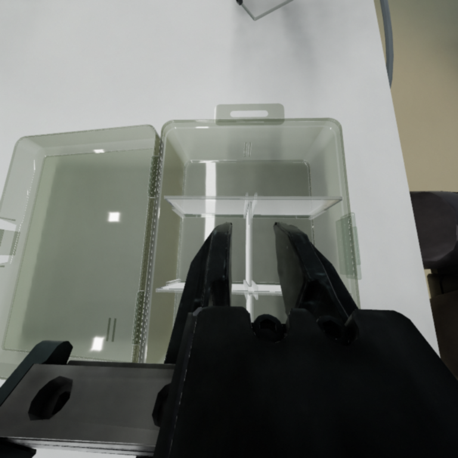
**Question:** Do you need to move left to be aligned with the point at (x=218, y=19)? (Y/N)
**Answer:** Y

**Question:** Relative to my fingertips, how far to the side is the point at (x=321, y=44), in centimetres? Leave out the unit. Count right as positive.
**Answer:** 7

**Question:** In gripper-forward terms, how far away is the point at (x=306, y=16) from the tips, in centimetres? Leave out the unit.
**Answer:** 19

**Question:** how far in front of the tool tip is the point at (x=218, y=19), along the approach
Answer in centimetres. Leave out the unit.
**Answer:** 19

